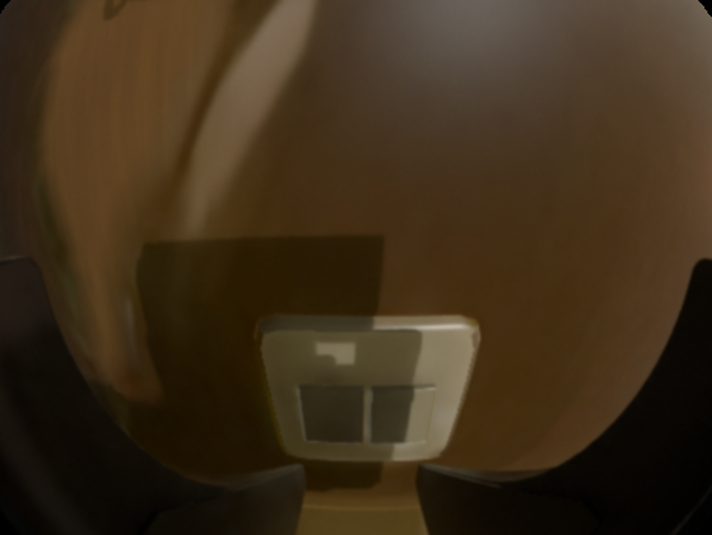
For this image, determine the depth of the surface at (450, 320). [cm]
Estimated at 10.2 centimetres.
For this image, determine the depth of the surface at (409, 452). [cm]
Estimated at 12.7 centimetres.
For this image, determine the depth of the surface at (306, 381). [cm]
Estimated at 11.1 centimetres.
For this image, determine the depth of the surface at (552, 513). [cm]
Estimated at 2.5 centimetres.
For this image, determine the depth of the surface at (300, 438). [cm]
Estimated at 12.5 centimetres.
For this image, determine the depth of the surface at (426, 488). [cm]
Estimated at 8.0 centimetres.
